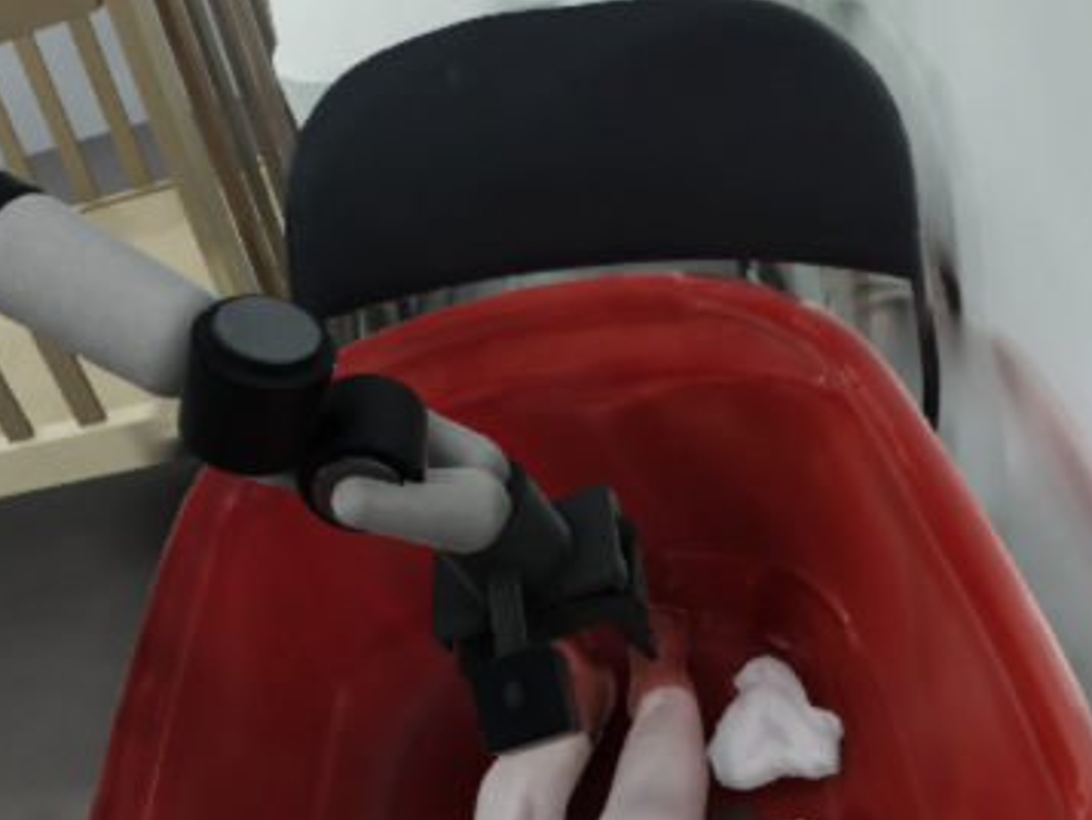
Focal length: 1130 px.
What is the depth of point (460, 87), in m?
0.742
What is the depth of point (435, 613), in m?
0.567
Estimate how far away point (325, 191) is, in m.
0.766
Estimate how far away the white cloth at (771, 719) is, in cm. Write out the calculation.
Real size: about 7.2 cm
Opposite edges: (715, 729), (828, 710)
Size in pixels = sqrt((828 - 715)^2 + (729 - 710)^2) = 115 px
Depth = focal length * real size / size in pixels = 1130 * 7.2 / 115 = 70.7 cm
